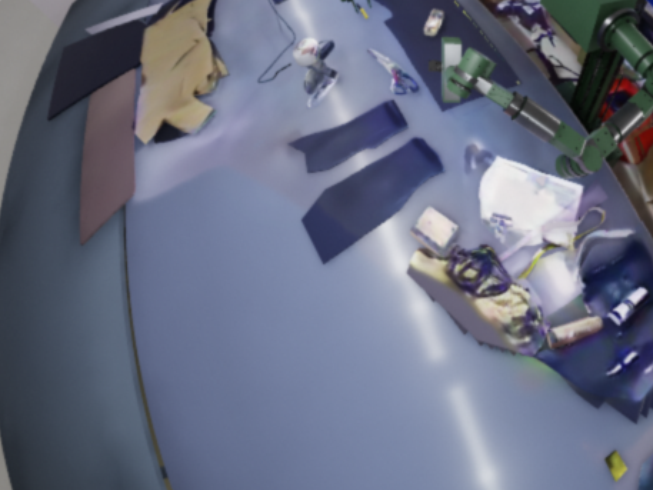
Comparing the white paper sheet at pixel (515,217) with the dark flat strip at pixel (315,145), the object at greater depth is the dark flat strip.
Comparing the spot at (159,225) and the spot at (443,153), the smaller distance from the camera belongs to the spot at (443,153).
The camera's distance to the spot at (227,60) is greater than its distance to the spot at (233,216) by 0.9 feet.
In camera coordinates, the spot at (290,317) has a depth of 3.6 feet.
